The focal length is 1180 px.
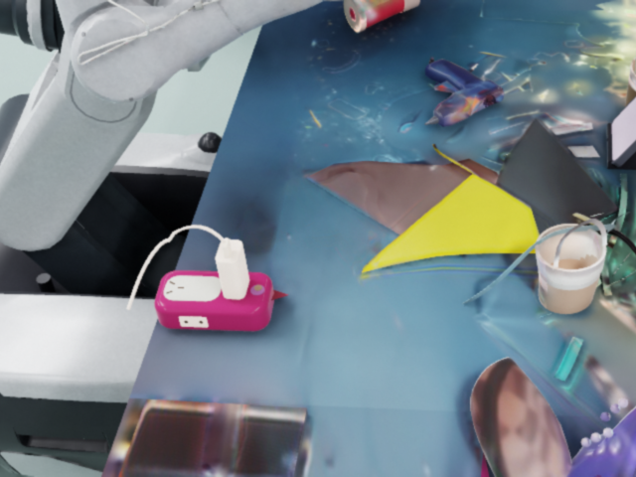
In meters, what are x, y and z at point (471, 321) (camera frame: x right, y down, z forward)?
(0.159, 0.086, 1.218)

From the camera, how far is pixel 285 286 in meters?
1.28

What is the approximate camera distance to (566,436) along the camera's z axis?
3.620 feet

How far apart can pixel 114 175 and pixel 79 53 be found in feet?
2.88

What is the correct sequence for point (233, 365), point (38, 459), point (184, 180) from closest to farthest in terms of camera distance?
1. point (233, 365)
2. point (38, 459)
3. point (184, 180)

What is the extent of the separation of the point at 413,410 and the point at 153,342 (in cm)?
28.9

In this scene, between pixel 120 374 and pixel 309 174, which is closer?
pixel 309 174

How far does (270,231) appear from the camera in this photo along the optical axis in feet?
4.41

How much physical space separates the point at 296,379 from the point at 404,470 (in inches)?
6.13

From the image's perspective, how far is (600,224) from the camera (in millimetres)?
1167

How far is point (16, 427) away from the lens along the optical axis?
73.17 inches

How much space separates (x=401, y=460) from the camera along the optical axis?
3.616ft

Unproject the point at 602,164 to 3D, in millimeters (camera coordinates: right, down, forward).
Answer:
(332, -86, 1373)

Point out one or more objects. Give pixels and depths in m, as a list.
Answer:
- blue glue gun (469, 98): 1.448 m
- magenta power strip (180, 288): 1.242 m
- brown paper sheet (385, 185): 1.379 m
- black paper sheet (534, 171): 1.372 m
- bright yellow paper sheet (489, 227): 1.310 m
- purple beaded craft (621, 446): 1.000 m

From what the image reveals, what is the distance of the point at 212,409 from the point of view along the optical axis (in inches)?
45.47

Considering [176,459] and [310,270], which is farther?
[310,270]

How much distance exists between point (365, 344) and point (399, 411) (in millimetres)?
94

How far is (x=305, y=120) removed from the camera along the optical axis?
4.874 ft
